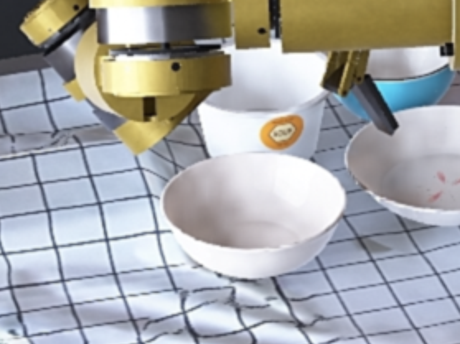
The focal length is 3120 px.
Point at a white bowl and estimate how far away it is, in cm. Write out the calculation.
Position in the image: (259, 204)
Edge pixels: (161, 214), (342, 214)
Size in the image = 342 - 161 = 181 px
Actual size ≈ 16.2 cm
Distance from the camera = focal length × actual size / size in the image = 3120 × 16.2 / 181 = 279.2 cm
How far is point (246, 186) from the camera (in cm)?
288.6
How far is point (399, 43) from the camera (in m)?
2.23
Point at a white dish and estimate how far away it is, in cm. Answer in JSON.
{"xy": [439, 167], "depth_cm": 295.1}
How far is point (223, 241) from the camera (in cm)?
284.7
